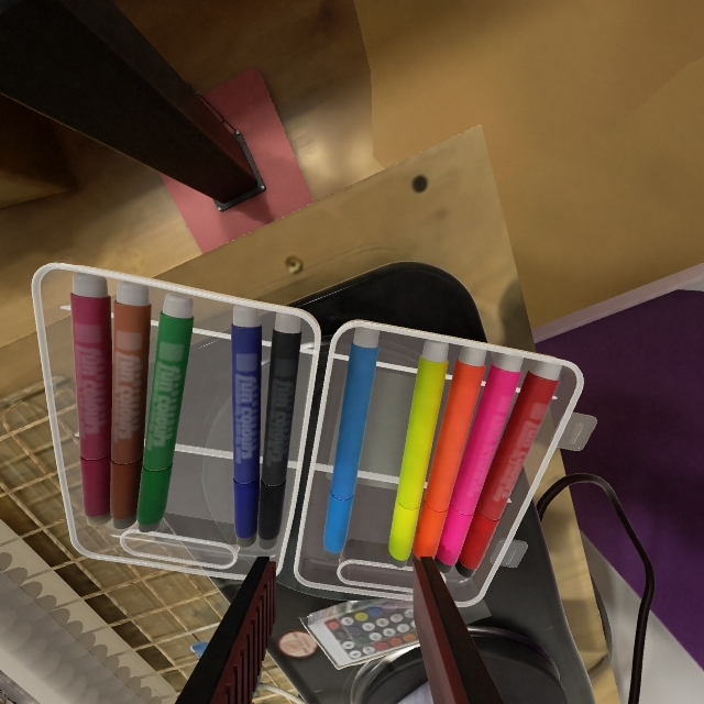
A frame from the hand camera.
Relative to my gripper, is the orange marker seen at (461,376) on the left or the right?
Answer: right
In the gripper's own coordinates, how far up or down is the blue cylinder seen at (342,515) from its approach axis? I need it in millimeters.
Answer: up 13
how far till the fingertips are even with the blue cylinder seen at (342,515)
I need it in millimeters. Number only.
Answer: 24
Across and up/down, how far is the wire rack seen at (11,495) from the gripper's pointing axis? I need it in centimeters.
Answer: left 23.7 / down 1.0
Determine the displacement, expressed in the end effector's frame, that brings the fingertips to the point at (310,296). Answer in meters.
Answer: left 0.016 / up 0.115 / forward 0.021
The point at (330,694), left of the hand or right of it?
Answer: left
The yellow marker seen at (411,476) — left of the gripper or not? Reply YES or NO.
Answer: NO
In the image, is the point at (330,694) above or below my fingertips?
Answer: below
